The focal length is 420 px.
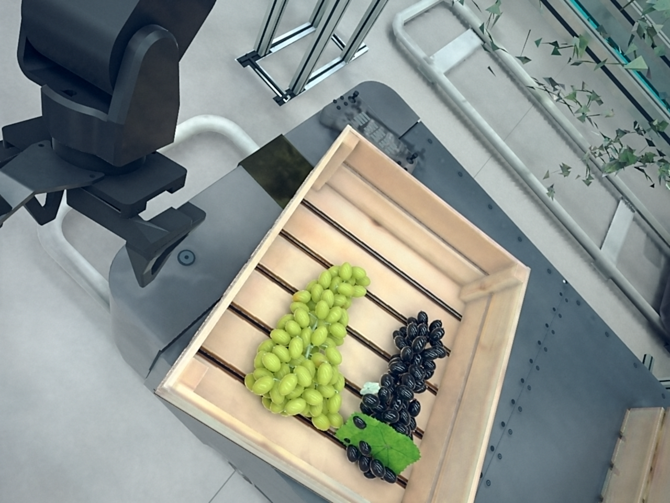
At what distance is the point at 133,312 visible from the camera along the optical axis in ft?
1.777

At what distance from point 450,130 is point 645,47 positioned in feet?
2.466

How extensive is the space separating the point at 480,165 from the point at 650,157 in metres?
0.874

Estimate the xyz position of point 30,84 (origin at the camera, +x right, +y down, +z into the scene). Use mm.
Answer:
(-761, -417, 1052)

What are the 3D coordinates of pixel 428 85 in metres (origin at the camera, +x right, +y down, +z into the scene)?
(0.392, -0.694, 1.760)

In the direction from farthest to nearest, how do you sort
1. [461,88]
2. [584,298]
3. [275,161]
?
[461,88] → [584,298] → [275,161]

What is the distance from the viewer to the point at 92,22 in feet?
0.717

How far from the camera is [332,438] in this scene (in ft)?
1.936

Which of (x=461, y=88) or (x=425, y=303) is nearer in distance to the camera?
(x=425, y=303)

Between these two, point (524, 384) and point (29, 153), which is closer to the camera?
point (29, 153)

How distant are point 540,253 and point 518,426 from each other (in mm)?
387

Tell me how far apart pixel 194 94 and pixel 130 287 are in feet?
2.881

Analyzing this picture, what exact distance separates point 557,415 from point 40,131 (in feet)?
2.922

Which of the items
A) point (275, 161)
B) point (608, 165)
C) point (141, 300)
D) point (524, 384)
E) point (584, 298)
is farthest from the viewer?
point (584, 298)

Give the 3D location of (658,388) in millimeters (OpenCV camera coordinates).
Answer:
(731, 310, 953)

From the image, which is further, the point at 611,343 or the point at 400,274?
the point at 611,343

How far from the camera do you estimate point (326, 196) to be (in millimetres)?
729

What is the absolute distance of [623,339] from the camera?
1724 mm

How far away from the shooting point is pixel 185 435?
92.9 centimetres

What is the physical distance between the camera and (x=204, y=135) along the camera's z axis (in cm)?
121.5

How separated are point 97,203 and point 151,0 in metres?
0.129

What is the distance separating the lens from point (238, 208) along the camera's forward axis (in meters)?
0.658

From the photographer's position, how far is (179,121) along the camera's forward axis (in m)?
1.196
